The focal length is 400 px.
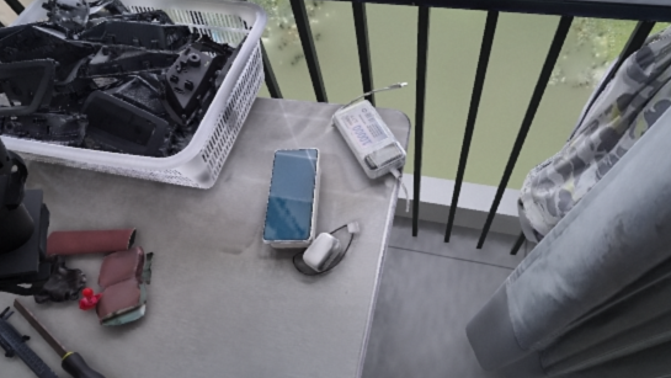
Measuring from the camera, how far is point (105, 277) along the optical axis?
0.638 m

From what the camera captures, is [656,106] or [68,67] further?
[68,67]

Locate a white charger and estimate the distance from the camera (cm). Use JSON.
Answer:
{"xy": [372, 129], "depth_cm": 69.6}

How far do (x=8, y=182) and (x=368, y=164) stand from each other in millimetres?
443

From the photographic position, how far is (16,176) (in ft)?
1.300

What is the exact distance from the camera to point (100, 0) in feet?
2.704

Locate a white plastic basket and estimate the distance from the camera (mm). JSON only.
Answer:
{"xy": [137, 164], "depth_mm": 586}

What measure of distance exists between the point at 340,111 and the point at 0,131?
597 millimetres

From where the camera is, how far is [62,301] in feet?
2.092

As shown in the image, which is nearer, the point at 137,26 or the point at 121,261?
the point at 121,261

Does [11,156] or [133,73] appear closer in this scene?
[11,156]

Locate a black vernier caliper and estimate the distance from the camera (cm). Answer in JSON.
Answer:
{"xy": [19, 342], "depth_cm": 61.6}

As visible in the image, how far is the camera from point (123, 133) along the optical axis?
2.317ft

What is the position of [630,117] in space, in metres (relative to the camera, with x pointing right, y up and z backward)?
(0.487, 0.117, -0.626)

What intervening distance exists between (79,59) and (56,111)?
0.102 metres

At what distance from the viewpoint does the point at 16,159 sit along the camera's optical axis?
0.382m

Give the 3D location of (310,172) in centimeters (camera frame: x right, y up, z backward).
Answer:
(-3.6, 2.4, -64.9)

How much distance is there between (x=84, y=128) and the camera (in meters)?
0.708

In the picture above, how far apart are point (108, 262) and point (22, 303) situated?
13.6cm

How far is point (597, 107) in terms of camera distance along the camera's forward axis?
704 millimetres
